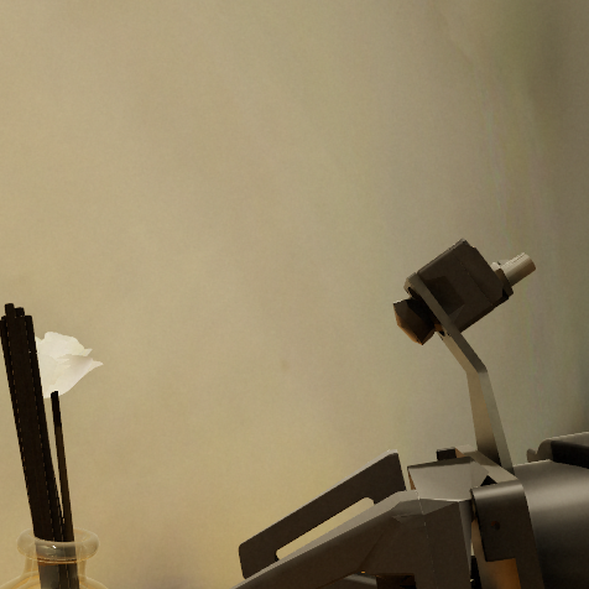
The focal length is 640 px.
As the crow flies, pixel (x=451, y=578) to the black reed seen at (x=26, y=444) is 153 millimeters.
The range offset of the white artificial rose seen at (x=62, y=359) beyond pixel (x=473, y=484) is 63 millimeters.
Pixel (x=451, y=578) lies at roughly 152 millimeters from the camera.
